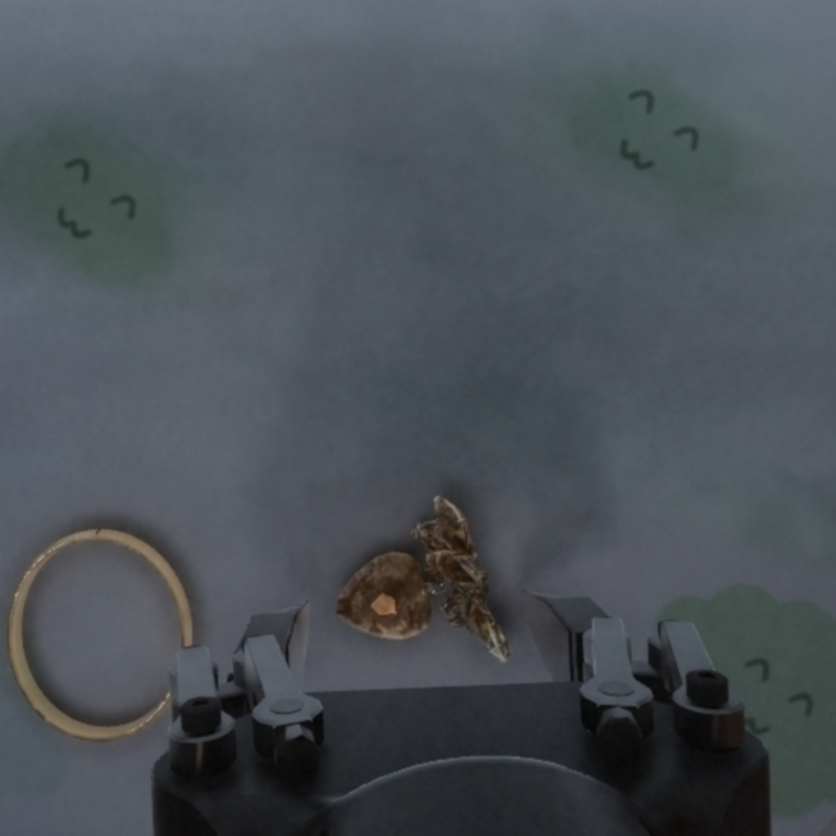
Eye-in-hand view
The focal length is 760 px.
Are the jaws nearer the spot at pixel (621,266) or the spot at pixel (163,673)?
spot at pixel (163,673)

